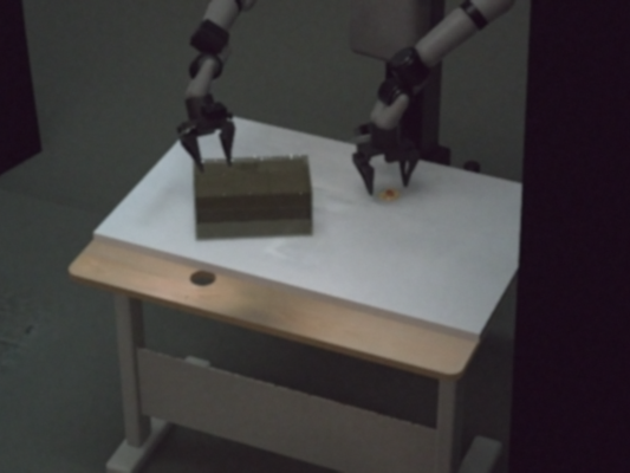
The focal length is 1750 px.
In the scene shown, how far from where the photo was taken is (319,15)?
535.5 cm

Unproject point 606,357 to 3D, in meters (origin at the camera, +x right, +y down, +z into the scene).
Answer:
(0.327, 0.136, 1.959)

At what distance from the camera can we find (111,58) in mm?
5144

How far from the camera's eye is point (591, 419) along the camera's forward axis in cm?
201.5

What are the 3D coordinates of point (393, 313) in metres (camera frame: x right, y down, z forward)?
(0.144, 0.143, 3.226)

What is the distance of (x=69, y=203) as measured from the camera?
4532 mm

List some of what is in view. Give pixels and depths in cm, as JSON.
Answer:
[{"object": "clear storage box", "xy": [225, 203], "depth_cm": 335.7}]

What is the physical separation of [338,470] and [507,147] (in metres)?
1.48

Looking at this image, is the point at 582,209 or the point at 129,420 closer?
the point at 582,209

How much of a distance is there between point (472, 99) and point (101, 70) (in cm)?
107.8

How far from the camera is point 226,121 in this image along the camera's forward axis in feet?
11.15

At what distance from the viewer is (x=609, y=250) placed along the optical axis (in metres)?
1.88

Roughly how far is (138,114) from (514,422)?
297.2 centimetres

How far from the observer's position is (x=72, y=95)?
497.5 centimetres

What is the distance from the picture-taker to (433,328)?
3205mm

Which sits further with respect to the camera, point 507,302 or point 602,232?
point 507,302

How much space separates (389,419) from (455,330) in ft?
1.02

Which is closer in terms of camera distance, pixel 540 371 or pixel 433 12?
pixel 540 371
